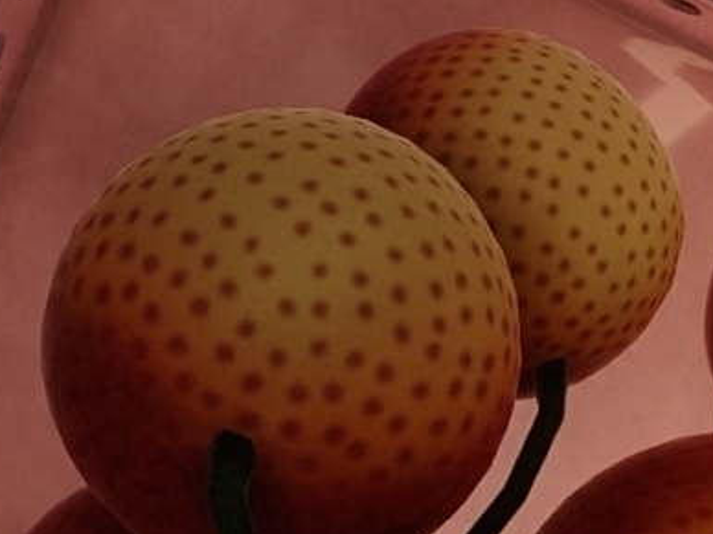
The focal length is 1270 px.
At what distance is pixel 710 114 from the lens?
0.25m

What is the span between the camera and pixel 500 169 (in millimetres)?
106

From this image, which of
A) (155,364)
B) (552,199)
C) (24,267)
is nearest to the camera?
(155,364)

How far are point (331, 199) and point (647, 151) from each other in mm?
42

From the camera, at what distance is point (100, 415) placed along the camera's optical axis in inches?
3.25

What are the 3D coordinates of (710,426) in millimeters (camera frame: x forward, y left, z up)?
(258, -73, -33)

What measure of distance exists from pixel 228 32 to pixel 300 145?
16.1cm

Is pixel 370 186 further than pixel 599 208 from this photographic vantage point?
No

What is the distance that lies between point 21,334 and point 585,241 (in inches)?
6.33

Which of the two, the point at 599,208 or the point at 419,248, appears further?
the point at 599,208

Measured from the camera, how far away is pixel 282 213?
8.0cm

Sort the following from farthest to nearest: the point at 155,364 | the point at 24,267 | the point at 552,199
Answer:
the point at 24,267
the point at 552,199
the point at 155,364

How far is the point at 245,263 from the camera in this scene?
79 mm

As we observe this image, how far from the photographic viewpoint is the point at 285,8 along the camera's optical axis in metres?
0.24

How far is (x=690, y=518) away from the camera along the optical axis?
96mm

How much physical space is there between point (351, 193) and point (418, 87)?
0.111 feet

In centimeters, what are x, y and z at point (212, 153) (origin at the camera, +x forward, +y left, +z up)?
(8.4, 1.0, 0.8)

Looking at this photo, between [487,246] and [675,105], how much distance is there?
17.3cm

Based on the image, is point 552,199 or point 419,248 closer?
point 419,248

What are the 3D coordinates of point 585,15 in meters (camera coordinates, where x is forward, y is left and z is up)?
(0.245, -0.044, 0.049)

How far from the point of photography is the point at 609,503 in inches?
3.98

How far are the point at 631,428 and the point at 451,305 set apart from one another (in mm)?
184

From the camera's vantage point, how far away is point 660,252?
11.2 cm
